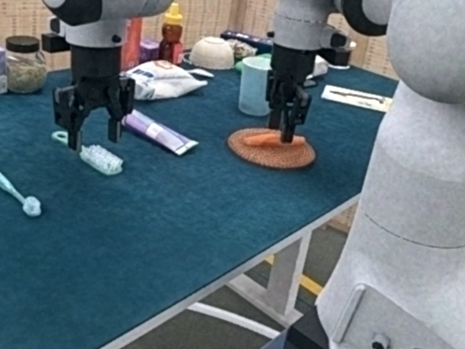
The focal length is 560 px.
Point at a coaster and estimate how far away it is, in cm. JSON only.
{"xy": [280, 155], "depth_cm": 97.6}
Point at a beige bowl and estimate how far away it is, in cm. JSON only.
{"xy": [209, 47], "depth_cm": 140.9}
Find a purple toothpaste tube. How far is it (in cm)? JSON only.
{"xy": [147, 123], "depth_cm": 98.3}
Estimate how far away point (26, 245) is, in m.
0.674
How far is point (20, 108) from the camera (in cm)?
104.1
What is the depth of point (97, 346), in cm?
55.0
